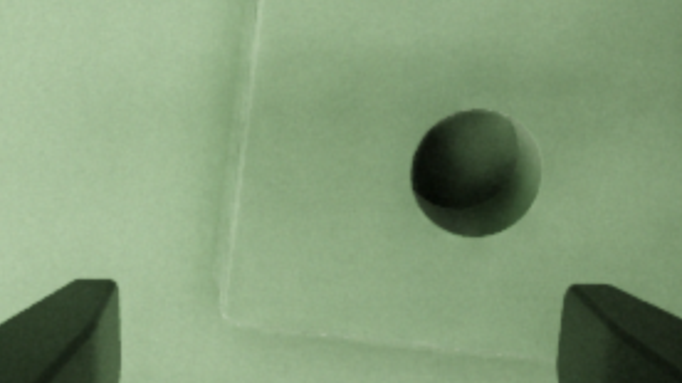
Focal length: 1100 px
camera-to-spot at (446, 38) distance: 14 centimetres
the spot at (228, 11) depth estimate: 15 centimetres
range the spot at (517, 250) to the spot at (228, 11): 5 centimetres
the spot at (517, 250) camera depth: 15 centimetres
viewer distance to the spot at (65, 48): 15 centimetres
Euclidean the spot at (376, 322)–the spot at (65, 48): 6 centimetres
